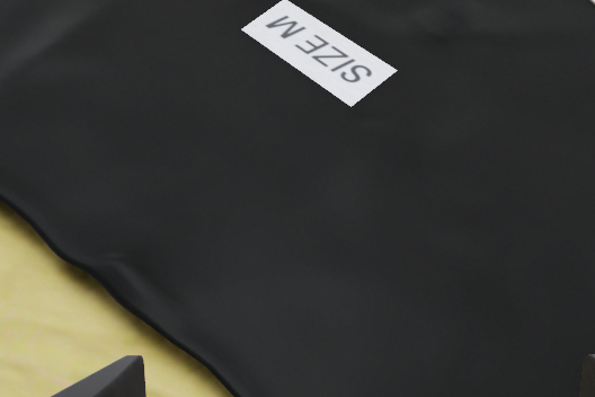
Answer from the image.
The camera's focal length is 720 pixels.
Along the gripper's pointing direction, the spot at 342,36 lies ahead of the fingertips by 19.2 centimetres.
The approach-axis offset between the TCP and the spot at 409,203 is 12.4 centimetres.
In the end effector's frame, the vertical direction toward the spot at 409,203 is down.
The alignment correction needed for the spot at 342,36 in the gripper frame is 0.4 centimetres right and 2.6 centimetres up.
